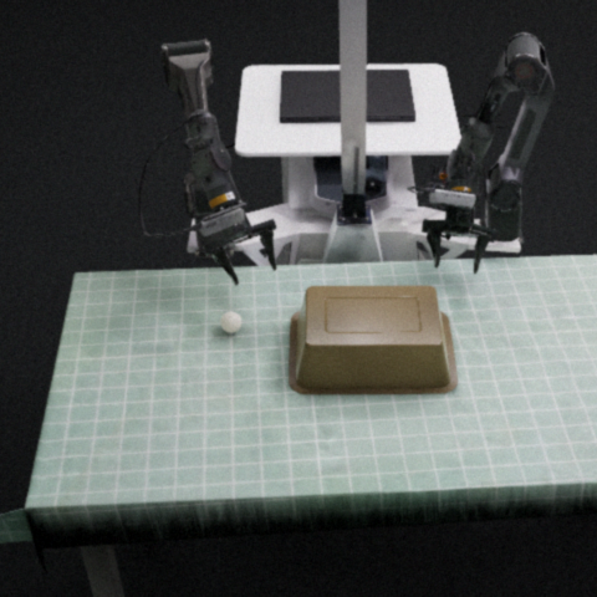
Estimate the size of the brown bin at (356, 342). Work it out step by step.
Physical size ≈ 30.8 cm
Edge pixels: (290, 340), (452, 340)
Size in the image = 452 − 290 = 162 px
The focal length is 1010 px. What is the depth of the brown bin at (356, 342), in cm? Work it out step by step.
Depth = focal length × physical size ÷ size in the image = 1010 × 30.8 ÷ 162 = 192.0 cm
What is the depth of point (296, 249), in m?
2.304
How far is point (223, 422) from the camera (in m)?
1.764
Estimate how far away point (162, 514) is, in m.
1.650
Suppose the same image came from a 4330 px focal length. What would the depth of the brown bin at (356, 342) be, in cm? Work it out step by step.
Depth = focal length × physical size ÷ size in the image = 4330 × 30.8 ÷ 162 = 823.2 cm
